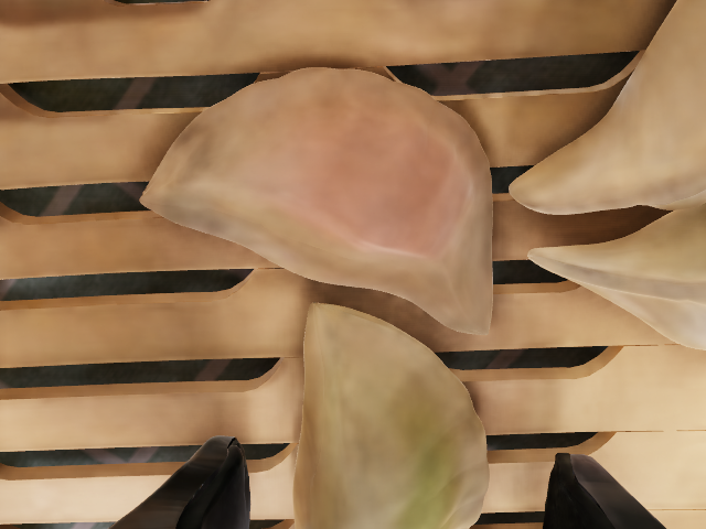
Question: Please tell me the depth of the spot at pixel (692,101) as seen from the camera.
Answer: 8.9 cm

Question: Under 20 cm from the camera, the dumpling at (403,411)? (Y/N)
Answer: Y

Question: Which object has the greater depth, the spot at pixel (1,283) or the spot at pixel (366,94)?
Answer: the spot at pixel (1,283)

Question: Tell me which of the spot at pixel (363,434) and the spot at pixel (86,424) is more distant from the lens.
Answer: the spot at pixel (86,424)

Question: Estimate how far from the lens the spot at pixel (148,127) is.
Answer: 11.2 cm

